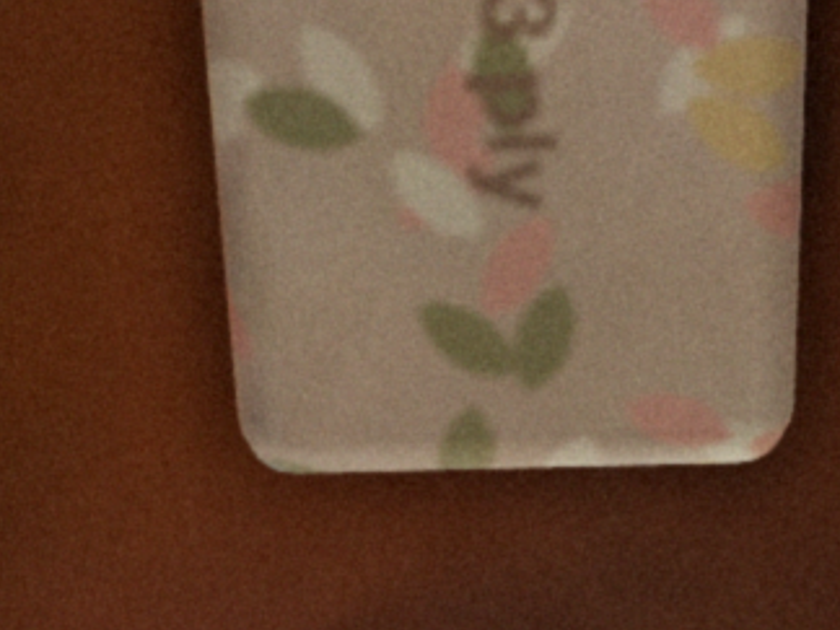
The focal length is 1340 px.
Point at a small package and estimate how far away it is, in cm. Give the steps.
Pixel: (452, 190)
Opposite edges: (202, 11), (805, 11)
Size in the image = 805 − 202 = 603 px
Real size ≈ 5.9 cm
Distance from the camera = focal length × real size ÷ size in the image = 1340 × 5.9 ÷ 603 = 13.1 cm
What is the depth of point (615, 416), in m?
0.141
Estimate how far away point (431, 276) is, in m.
0.137
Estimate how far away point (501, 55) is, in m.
0.131
